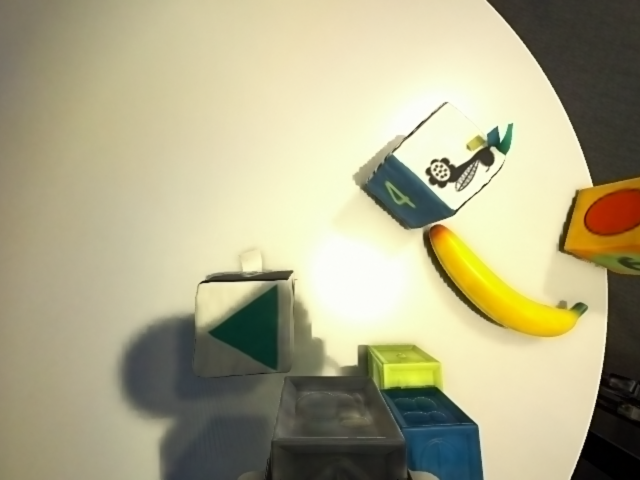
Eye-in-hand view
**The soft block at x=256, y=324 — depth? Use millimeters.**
195 millimeters or so.

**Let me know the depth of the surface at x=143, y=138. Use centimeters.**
Maybe 28.4 centimeters.

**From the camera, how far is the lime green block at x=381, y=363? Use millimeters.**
The depth is 230 millimeters.

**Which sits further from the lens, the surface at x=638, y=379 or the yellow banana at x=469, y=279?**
The surface at x=638, y=379, by depth.

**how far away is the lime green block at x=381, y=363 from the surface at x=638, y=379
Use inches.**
~61.3 inches

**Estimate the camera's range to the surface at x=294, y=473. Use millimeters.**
It's roughly 99 millimeters from the lens.

